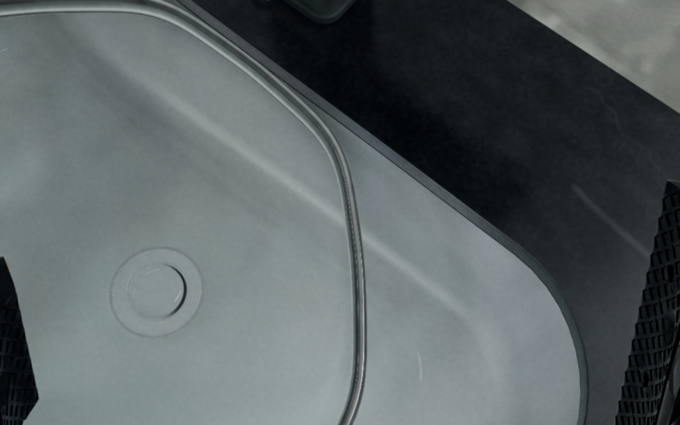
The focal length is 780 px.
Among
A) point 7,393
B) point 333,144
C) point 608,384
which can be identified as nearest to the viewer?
point 7,393

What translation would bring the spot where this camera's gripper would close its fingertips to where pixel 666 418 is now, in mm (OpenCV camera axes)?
(37, 14, -58)

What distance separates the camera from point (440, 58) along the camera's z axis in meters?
0.360

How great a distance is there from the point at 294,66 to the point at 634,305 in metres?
0.181

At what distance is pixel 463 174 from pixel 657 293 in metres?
0.231

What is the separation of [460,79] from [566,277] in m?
0.102

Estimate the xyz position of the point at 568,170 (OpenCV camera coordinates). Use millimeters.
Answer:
(100, -18, 339)

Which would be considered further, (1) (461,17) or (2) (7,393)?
(1) (461,17)

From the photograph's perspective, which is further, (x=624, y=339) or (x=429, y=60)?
(x=429, y=60)

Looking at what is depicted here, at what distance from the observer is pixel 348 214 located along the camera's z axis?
1.139 ft

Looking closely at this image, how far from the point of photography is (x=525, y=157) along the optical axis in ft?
1.121

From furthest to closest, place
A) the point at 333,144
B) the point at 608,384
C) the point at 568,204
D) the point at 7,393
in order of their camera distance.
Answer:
the point at 333,144
the point at 568,204
the point at 608,384
the point at 7,393

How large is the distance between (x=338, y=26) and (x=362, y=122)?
0.171 ft

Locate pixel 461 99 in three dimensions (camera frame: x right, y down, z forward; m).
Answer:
(0.055, -0.051, 0.352)

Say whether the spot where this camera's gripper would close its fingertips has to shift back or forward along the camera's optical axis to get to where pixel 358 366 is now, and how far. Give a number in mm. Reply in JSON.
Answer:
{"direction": "forward", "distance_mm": 181}

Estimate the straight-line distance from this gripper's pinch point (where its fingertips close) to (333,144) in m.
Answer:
0.220

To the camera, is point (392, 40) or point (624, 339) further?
point (392, 40)

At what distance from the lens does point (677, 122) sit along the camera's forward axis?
34.8 centimetres

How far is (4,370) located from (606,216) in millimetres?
273

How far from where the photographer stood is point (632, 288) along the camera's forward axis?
0.320m

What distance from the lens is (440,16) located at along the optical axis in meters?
0.369

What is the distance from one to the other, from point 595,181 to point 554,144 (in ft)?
0.078

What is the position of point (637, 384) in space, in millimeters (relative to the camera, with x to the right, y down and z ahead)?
(45, 26, 117)

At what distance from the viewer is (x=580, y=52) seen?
1.186 ft

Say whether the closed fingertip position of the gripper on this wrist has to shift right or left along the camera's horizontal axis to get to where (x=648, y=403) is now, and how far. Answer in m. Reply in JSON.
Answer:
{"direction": "right", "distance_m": 0.046}

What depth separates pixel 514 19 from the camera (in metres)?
0.368

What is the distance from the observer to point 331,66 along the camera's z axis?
359 millimetres
